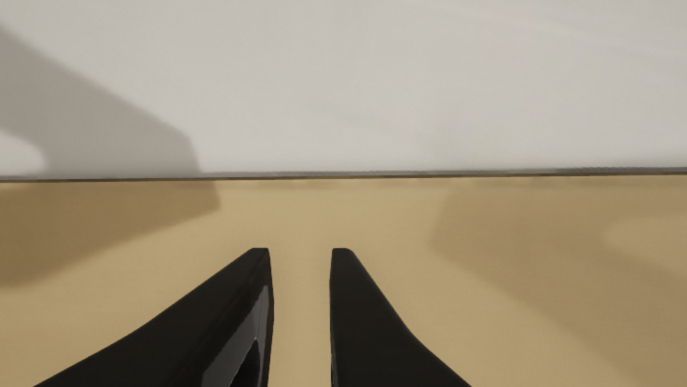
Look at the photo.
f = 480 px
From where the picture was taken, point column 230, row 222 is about 108 mm away.
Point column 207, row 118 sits 105 mm from the camera.
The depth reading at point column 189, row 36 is 100 mm.
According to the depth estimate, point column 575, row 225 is 108 mm from the camera.
